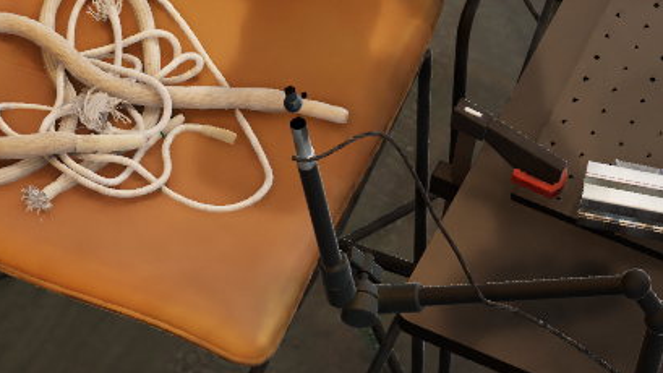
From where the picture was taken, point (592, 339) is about 3.55 metres away.
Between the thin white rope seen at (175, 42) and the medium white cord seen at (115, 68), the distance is 0.07 metres.
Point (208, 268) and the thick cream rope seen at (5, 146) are 0.20 metres apart.
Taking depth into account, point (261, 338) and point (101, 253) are 0.16 metres apart.
